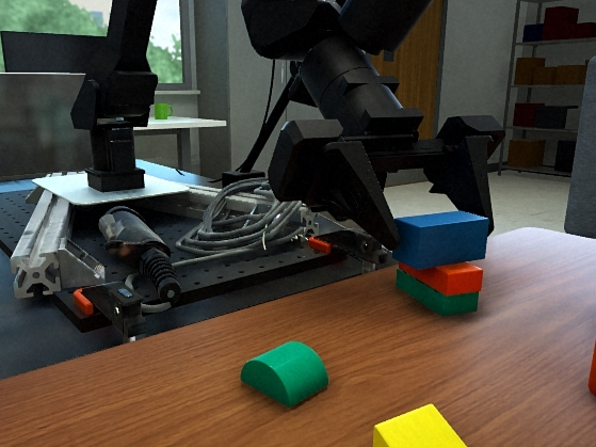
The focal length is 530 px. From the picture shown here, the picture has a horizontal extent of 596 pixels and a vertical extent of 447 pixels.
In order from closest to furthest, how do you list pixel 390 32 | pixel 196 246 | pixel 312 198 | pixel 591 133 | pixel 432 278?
pixel 432 278
pixel 312 198
pixel 390 32
pixel 196 246
pixel 591 133

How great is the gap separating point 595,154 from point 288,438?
132.3 centimetres

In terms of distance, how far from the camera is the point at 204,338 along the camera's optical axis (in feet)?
1.042

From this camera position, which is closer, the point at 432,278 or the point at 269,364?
the point at 269,364

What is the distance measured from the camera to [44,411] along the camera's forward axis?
24.2cm

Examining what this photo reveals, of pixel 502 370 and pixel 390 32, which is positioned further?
pixel 390 32

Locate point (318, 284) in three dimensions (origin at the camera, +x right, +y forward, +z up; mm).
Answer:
(20, 535, -61)

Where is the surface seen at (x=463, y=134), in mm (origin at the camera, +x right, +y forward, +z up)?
(134, 439, 71)

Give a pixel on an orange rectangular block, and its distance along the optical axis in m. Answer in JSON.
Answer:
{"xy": [461, 272], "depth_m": 0.349}

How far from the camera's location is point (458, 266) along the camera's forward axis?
36.1 centimetres

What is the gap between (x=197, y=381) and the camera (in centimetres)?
27.0

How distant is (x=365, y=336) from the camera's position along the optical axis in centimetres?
32.5

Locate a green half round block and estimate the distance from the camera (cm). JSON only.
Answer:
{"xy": [303, 373], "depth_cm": 25.7}

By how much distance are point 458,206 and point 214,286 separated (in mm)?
230

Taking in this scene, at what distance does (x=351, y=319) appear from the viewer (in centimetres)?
34.9

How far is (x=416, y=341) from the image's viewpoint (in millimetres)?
319

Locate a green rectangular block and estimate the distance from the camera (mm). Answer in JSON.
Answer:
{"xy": [447, 308], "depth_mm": 354}

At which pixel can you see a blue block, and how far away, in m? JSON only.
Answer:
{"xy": [429, 235], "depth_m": 0.349}

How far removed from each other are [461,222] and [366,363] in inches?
4.89

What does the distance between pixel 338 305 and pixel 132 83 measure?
429 millimetres

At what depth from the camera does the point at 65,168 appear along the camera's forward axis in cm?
114.0
